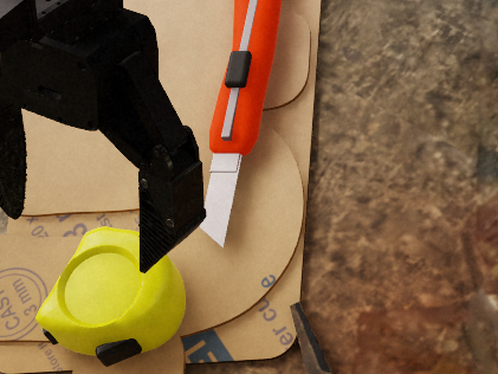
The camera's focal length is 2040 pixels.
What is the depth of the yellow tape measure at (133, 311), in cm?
125.3
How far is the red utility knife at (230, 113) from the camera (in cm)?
127.5
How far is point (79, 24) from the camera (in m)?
1.07
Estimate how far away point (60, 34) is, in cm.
107.9
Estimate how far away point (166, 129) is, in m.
1.09
